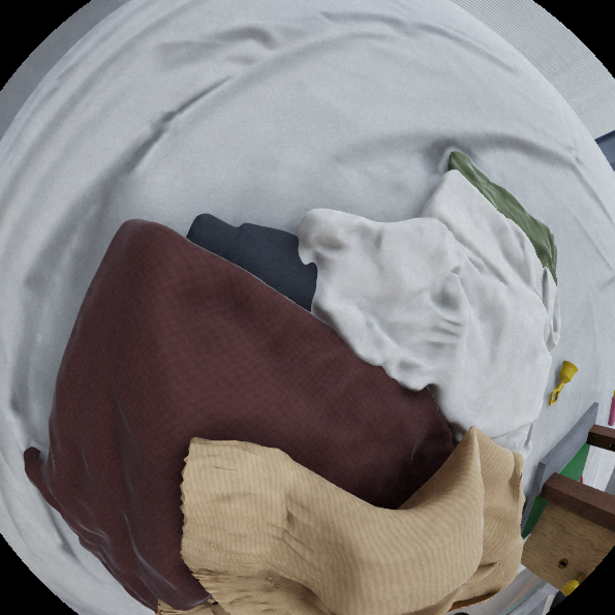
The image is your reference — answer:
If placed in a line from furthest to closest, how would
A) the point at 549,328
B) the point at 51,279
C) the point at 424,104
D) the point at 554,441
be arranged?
the point at 554,441
the point at 424,104
the point at 549,328
the point at 51,279

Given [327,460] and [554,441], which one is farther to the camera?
[554,441]

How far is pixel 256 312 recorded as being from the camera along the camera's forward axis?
0.356 feet

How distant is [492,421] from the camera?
0.141 metres

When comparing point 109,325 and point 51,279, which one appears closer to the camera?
point 109,325

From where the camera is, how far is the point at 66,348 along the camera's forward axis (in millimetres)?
96

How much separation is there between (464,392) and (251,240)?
0.518 feet

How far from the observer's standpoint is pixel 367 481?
0.115m

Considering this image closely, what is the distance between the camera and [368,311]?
14.6cm

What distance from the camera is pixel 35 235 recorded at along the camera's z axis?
0.120 metres

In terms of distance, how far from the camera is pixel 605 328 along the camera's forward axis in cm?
27.9

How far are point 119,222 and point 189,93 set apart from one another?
0.399ft

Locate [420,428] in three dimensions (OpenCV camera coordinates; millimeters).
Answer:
(67, 72, 137)

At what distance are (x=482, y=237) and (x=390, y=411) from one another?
0.147m

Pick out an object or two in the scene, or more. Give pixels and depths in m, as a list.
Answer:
- tan cloth [467,537]: 0.056 m
- bell [565,368]: 0.216 m
- white shirt [471,300]: 0.151 m

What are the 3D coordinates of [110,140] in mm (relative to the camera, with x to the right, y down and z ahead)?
(-154, -131, 135)

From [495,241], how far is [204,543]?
262 millimetres

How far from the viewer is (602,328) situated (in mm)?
273
